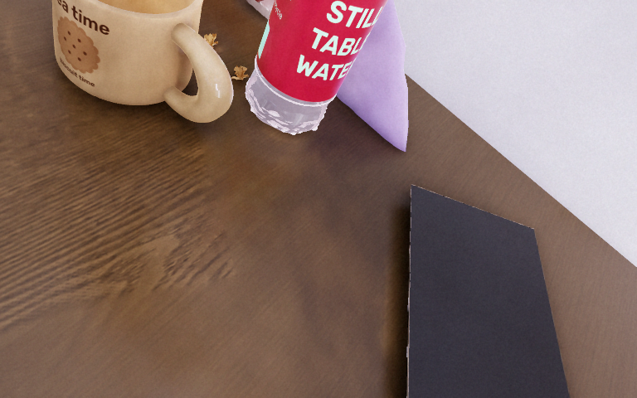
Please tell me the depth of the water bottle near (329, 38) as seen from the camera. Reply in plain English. Seen from the camera, the water bottle near (329, 38) lies at a depth of 10.9 in.
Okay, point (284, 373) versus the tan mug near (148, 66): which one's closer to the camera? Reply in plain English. Measured from the camera, the closer of point (284, 373) and the tan mug near (148, 66) is point (284, 373).
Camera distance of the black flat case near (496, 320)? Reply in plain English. The depth of the black flat case near (496, 320) is 12.0 in.
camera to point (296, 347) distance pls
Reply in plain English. The z-distance from the camera to point (296, 347) is 10.0 in.
